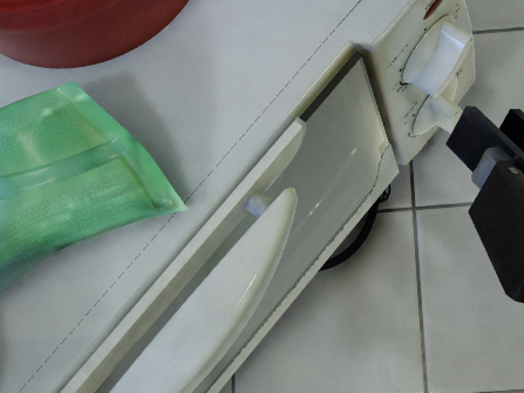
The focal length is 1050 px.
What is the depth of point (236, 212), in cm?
43.8
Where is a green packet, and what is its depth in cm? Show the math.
Location: (77, 181)
Edges: (2, 106), (73, 247)
Apparent size = √((73 - 2)² + (247 - 106)²) = 158 px
Real size ≈ 6.3 cm
Depth = focal length · real size / apparent size = 1050 · 6.3 / 158 = 41.9 cm
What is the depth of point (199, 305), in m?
0.419
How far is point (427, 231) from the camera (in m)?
0.628
